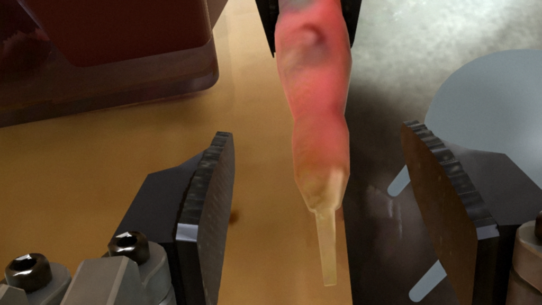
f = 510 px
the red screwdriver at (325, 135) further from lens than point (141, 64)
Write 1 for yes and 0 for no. 0
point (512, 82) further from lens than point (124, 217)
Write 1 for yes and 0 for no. 1
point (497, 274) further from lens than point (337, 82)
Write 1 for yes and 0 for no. 0
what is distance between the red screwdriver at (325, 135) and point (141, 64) 223 mm
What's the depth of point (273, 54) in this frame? 151 mm
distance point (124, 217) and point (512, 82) 706 mm
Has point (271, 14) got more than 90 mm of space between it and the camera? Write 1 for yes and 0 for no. 1
